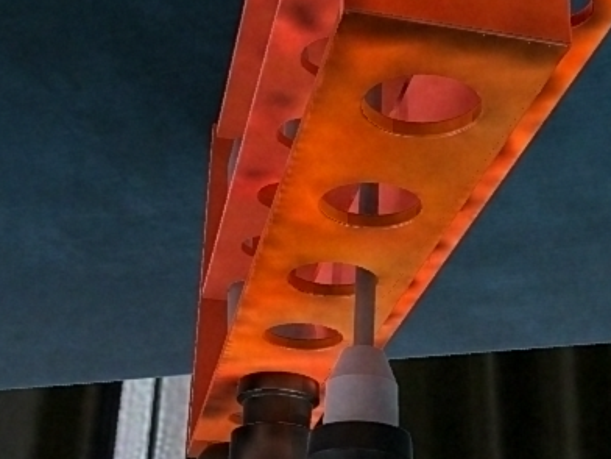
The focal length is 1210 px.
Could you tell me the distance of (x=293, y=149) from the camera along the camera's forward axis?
14.1cm

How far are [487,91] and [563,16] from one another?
0.039ft

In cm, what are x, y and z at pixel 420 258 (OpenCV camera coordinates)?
(1.6, 0.4, 16.7)

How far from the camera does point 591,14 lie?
16.3cm

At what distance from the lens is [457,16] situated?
0.384ft

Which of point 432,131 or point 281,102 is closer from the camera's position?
point 432,131

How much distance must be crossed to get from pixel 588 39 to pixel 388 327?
0.121 metres

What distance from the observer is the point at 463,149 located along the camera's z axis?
138 millimetres

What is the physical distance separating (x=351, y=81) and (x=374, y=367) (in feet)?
0.168

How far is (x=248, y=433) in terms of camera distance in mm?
211

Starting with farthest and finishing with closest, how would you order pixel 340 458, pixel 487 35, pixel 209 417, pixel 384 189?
pixel 209 417 → pixel 384 189 → pixel 340 458 → pixel 487 35

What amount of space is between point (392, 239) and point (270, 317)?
36 millimetres

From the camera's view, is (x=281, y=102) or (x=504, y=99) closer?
(x=504, y=99)

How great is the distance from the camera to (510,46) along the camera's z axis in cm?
11.9

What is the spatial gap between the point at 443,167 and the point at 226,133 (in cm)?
16.6

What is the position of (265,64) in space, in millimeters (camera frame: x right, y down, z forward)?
(-6, -26, 194)

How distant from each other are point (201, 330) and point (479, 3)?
0.177m

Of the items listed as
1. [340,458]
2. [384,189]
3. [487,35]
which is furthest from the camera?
[384,189]

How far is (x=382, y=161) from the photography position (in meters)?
0.142

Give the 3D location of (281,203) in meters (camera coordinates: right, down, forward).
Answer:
(-0.003, -0.003, 0.154)

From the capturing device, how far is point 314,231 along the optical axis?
16.1cm

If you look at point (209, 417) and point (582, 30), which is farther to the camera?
point (209, 417)

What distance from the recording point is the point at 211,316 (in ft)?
0.939
